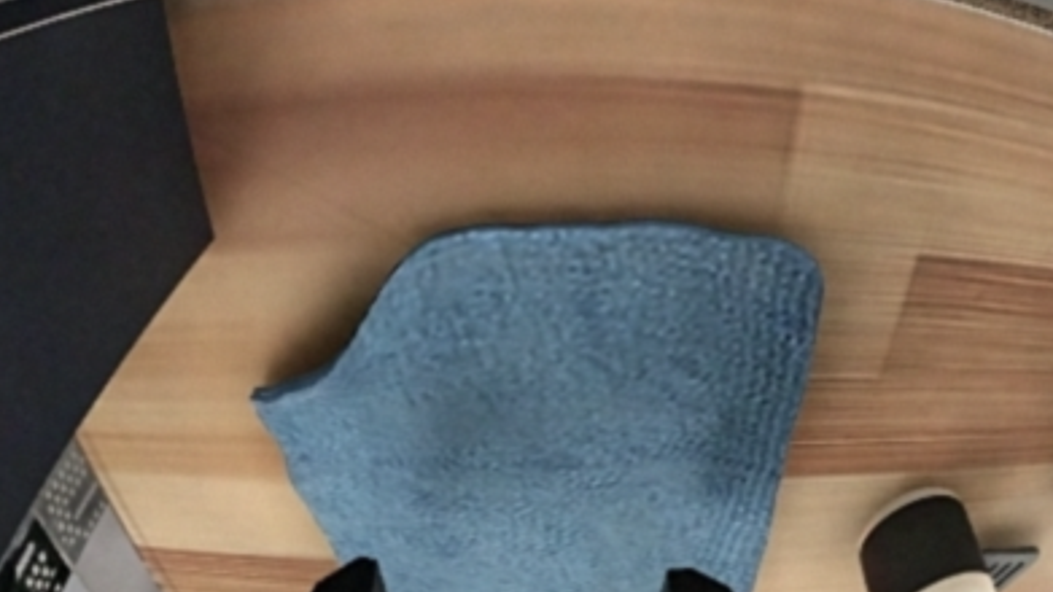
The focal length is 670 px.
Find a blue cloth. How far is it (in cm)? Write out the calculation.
Location: (521, 391)
Endpoints: (266, 428), (799, 409)
Size in pixels = sqrt((799 - 266)**2 + (428 - 409)**2) = 533 px
True size ~ 10.8 cm
Depth = focal length * true size / size in pixels = 670 * 10.8 / 533 = 13.6 cm
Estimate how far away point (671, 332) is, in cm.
11.8
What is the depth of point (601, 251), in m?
0.109
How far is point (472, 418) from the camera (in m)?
0.131
